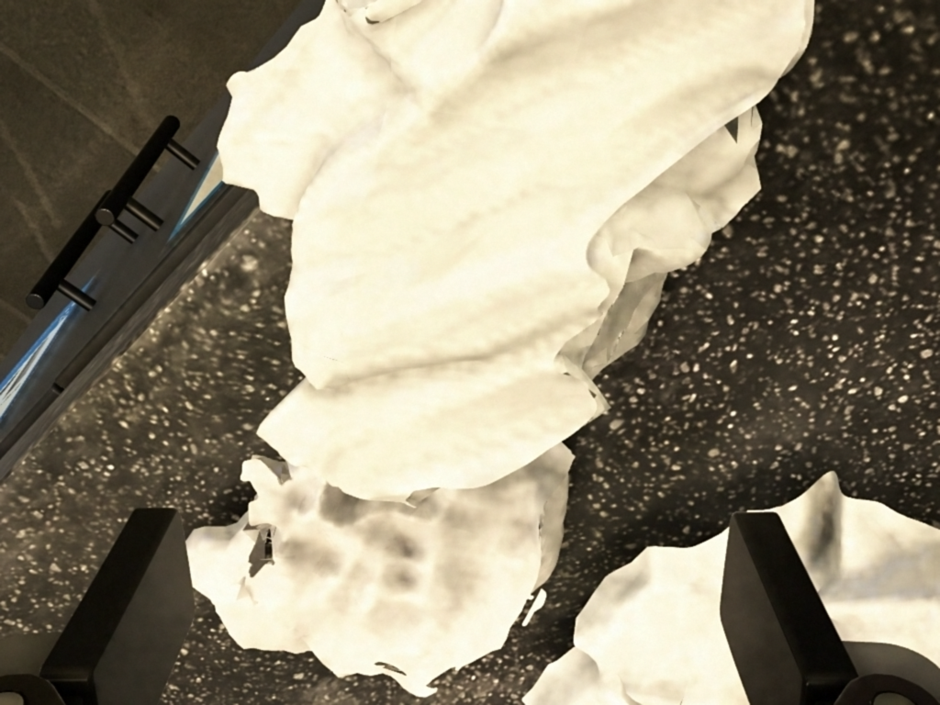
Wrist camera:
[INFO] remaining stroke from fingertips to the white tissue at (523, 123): 5.9 cm.
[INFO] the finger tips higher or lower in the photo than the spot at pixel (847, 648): Higher.
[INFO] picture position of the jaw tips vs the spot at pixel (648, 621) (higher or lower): Higher.
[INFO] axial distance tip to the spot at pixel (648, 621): 9.3 cm.
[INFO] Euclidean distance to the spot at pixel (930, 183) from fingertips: 16.9 cm.
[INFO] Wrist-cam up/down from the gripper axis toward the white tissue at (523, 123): Up.
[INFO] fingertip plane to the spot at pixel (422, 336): 4.3 cm.
